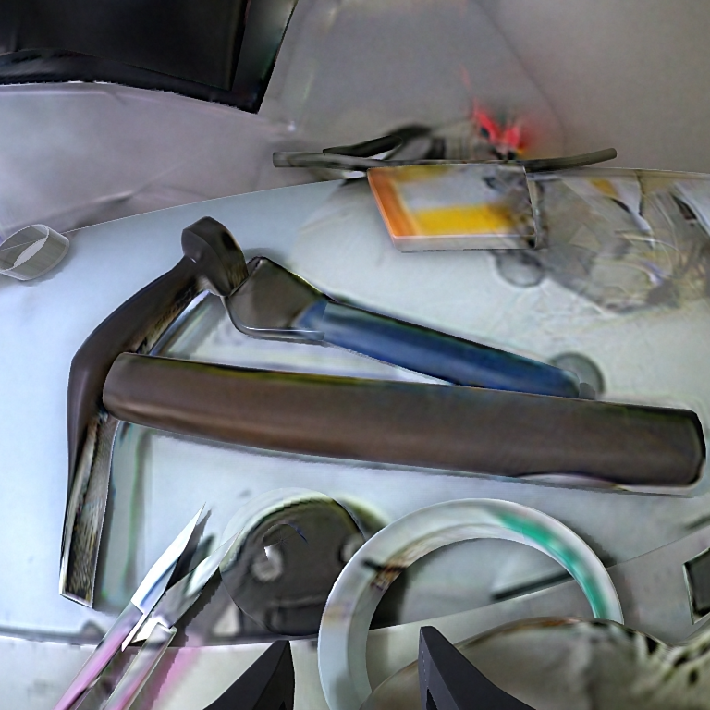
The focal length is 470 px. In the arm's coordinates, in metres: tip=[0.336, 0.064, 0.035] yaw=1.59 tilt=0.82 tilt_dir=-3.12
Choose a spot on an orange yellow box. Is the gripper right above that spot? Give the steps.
Orange yellow box: pixel (416, 217)
Going straight down, the gripper lands at: (357, 655)
Gap right in the picture ≈ 0.034 m
Gap up in the picture ≈ 0.184 m
Picture right, in the arm's axes = (cos(yaw), sin(yaw)) = (cos(1.59), sin(1.59)) = (-0.019, 1.000)
Picture up, in the arm's axes = (-sin(yaw), cos(yaw)) = (-1.000, -0.019)
Move = gap right × picture right + gap up × picture up = 0.034 × (-0.019, 1.000) + 0.184 × (-1.000, -0.019) = (-0.185, 0.031) m
Target = tip + move = (0.336, 0.064) + (-0.185, 0.031) = (0.151, 0.095) m
Length of the move = √((-0.185)² + 0.031²) = 0.188 m
Lined up (within 0.02 m)? 0.188 ≥ 0.02, so no
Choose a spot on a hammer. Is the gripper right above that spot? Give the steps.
Hammer: pixel (517, 422)
Going straight down, the gripper lands at: (357, 655)
Gap right in the picture ≈ 0.051 m
Gap up in the picture ≈ 0.065 m
Picture right, in the arm's axes = (cos(yaw), sin(yaw)) = (cos(1.59), sin(1.59)) = (-0.019, 1.000)
Picture up, in the arm's axes = (-sin(yaw), cos(yaw)) = (-1.000, -0.019)
Move = gap right × picture right + gap up × picture up = 0.051 × (-0.019, 1.000) + 0.065 × (-1.000, -0.019) = (-0.066, 0.050) m
Target = tip + move = (0.336, 0.064) + (-0.066, 0.050) = (0.270, 0.114) m
Length of the move = √((-0.066)² + 0.050²) = 0.083 m
Lined up (within 0.02 m)? 0.083 ≥ 0.02, so no
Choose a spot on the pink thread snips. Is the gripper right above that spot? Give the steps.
Pink thread snips: pixel (139, 617)
Going straight down, the gripper lands at: (357, 655)
Gap right in the picture ≈ -0.067 m
Gap up in the picture ≈ 0.008 m
Picture right, in the arm's axes = (cos(yaw), sin(yaw)) = (cos(1.59), sin(1.59)) = (-0.019, 1.000)
Picture up, in the arm's axes = (-sin(yaw), cos(yaw)) = (-1.000, -0.019)
Move = gap right × picture right + gap up × picture up = -0.067 × (-0.019, 1.000) + 0.008 × (-1.000, -0.019) = (-0.007, -0.067) m
Target = tip + move = (0.336, 0.064) + (-0.007, -0.067) = (0.329, -0.003) m
Length of the move = √((-0.007)² + (-0.067)²) = 0.067 m
Lined up (within 0.02 m)? 0.067 ≥ 0.02, so no
